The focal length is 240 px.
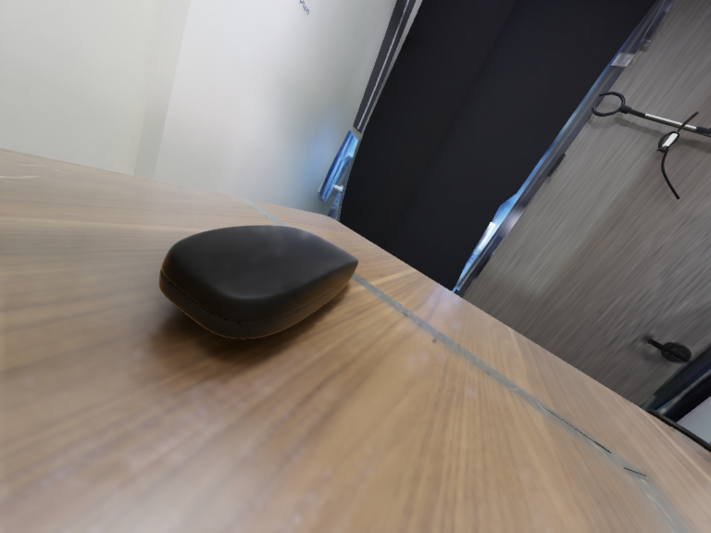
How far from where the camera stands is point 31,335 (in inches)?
2.99

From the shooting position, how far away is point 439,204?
4.923 ft

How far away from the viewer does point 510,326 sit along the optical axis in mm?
1411

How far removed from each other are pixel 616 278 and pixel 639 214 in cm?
31.8

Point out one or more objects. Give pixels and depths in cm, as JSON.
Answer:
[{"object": "black glasses case", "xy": [286, 287], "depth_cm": 10.7}]

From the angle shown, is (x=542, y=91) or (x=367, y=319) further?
(x=542, y=91)

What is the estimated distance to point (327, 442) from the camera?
89mm

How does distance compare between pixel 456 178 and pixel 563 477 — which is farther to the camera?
pixel 456 178

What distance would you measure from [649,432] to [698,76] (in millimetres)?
1708

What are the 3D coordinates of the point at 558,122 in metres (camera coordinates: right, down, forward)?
(1.028, -0.729, 1.224)

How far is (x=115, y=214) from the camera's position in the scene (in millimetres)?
156

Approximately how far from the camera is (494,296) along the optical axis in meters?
1.434

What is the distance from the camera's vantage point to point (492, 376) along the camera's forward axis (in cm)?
20.1

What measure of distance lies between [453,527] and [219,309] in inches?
4.40

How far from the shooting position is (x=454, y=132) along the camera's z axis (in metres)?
1.434

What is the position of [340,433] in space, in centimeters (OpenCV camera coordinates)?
(-0.6, 6.5, 9.5)

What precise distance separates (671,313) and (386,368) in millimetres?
1760

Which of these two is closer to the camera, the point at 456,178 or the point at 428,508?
the point at 428,508
